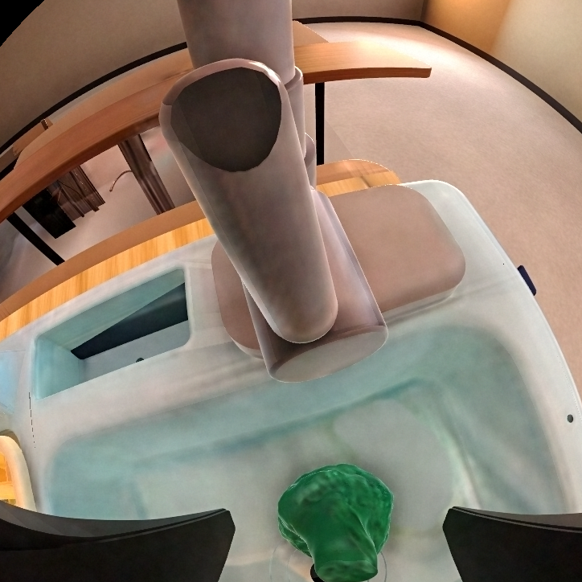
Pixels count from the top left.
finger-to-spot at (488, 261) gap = 11.6 cm
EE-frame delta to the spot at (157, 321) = left by 9.1 cm, then up by 5.2 cm, then forward by 6.5 cm
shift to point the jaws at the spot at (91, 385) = left by 9.8 cm, then up by 3.9 cm
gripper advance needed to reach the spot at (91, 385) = 1.7 cm
